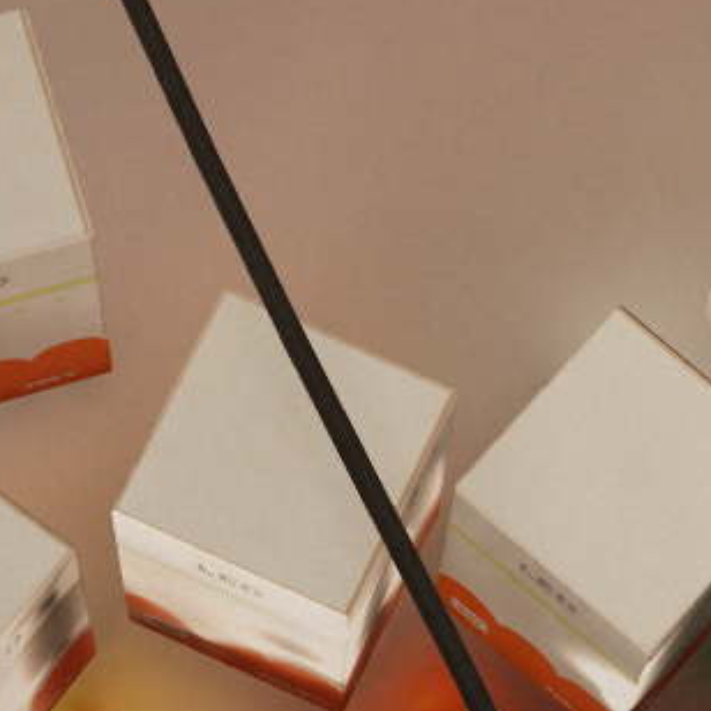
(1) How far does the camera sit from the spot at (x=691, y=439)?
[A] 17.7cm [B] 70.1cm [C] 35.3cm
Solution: B
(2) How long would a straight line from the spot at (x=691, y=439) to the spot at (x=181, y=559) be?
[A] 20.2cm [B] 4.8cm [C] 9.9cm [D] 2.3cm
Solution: C
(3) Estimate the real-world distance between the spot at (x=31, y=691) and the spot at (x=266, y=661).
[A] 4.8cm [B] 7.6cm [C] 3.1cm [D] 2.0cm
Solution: A
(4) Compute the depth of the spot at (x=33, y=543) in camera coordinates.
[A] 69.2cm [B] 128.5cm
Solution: A
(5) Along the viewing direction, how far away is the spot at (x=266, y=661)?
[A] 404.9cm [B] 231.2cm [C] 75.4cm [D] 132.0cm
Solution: C
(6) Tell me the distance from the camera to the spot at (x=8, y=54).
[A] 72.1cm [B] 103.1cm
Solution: A
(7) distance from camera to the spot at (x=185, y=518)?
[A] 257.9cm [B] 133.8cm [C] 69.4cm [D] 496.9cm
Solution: C
